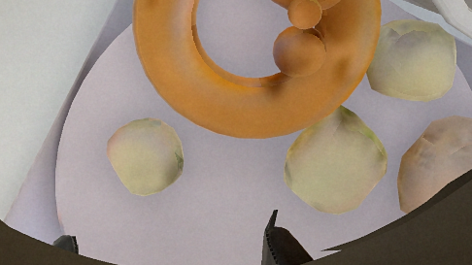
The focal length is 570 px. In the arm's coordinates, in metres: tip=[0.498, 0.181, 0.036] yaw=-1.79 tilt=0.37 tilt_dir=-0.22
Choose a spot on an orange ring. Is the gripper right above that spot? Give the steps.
Orange ring: pixel (321, 68)
Spot straight below the gripper: (168, 171)
Error right in the picture: about 0.039 m
Error up in the picture: about 0.029 m
Picture right, in the arm's axes = (cos(yaw), sin(yaw)) = (cos(-1.79), sin(-1.79)) = (-0.217, -0.976)
Picture up, in the arm's axes = (-sin(yaw), cos(yaw)) = (0.976, -0.217)
Move = error right * picture right + error up * picture up = 0.039 * (-0.217, -0.976) + 0.029 * (0.976, -0.217) = (0.020, -0.044) m
Target = tip + move = (0.498, 0.181) + (0.020, -0.044) = (0.518, 0.137) m
Distance to move = sqrt(0.020^2 + (-0.044)^2) = 0.048 m
Lined up (within 0.02 m)? 0.048 >= 0.02, so no
